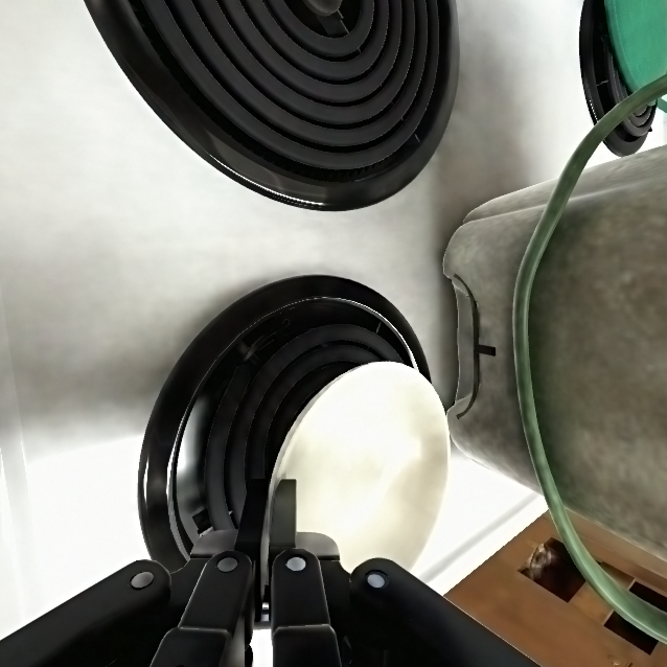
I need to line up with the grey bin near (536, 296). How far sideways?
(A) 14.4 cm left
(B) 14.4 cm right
B
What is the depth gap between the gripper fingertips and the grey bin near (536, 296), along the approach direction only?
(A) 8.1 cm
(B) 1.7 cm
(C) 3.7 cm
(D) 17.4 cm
A
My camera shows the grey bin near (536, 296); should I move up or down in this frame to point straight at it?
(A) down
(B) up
B
